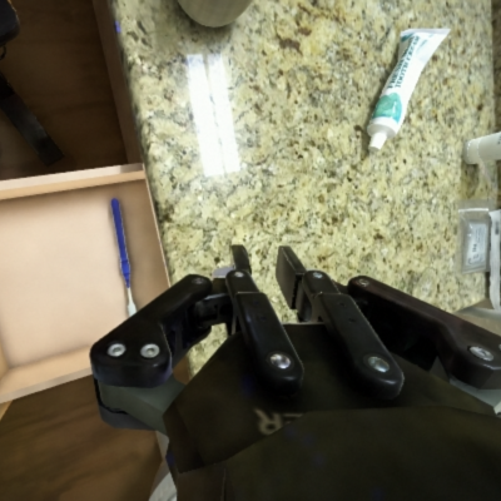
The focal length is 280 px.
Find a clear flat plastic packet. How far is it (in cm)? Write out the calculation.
Pixel: (470, 254)
Opposite edges: (475, 199), (475, 272)
Apparent span = 272 - 199 = 73 px
Real span ≈ 11.8 cm
Distance from the camera = focal length * real span / apparent span = 280 * 11.8 / 73 = 45.3 cm
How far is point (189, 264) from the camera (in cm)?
31.7
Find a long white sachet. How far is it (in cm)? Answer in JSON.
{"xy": [496, 224], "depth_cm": 45.4}
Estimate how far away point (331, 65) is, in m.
0.348
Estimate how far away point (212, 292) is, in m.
0.121
